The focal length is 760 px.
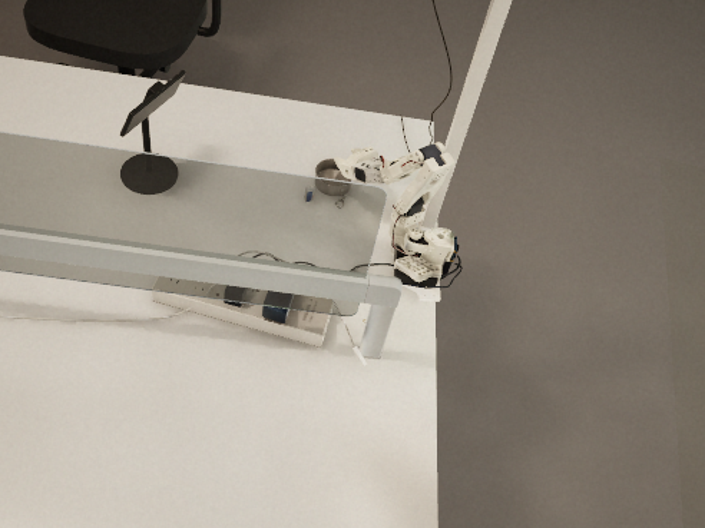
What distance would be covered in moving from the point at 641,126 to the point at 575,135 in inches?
12.21

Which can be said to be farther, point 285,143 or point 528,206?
point 528,206

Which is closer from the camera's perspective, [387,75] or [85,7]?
[85,7]

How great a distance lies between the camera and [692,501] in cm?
204.7

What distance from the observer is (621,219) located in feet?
8.835

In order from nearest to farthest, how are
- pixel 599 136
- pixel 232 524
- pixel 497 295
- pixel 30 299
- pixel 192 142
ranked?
1. pixel 232 524
2. pixel 30 299
3. pixel 192 142
4. pixel 497 295
5. pixel 599 136

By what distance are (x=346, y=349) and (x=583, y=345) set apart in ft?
4.109

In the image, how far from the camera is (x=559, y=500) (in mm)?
1995

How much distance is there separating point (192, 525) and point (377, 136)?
35.84 inches

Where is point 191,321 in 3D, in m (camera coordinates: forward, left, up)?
(1.292, 0.274, -0.097)

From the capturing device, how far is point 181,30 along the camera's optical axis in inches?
87.65

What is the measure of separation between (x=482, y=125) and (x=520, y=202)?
1.327 ft

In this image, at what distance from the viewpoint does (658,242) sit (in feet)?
8.687

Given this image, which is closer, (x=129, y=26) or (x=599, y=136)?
(x=129, y=26)

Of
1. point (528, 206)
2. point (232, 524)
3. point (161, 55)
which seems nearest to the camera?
point (232, 524)

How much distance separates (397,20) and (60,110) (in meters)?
2.017

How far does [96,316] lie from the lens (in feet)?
4.168

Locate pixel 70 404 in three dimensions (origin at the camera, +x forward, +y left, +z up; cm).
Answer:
(116.8, 43.2, -21.6)

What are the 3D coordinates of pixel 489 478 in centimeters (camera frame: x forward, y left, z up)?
(200.4, -36.0, -56.6)

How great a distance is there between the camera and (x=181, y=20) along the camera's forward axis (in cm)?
225.6

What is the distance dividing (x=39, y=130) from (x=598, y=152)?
2.098 meters

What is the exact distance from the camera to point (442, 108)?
2.940 meters

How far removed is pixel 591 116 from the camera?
9.975ft
